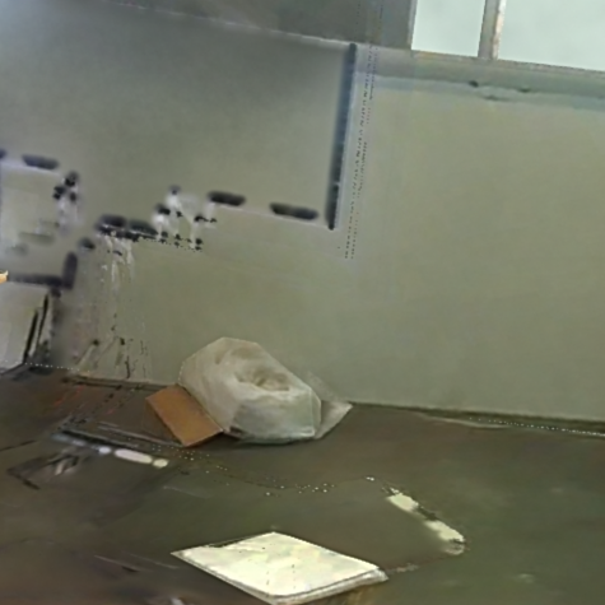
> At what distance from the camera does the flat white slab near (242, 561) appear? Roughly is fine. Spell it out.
two hundred fifty-four centimetres
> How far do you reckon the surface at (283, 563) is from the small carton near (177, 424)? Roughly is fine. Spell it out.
sixty-five centimetres
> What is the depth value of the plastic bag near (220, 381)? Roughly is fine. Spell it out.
three hundred ten centimetres
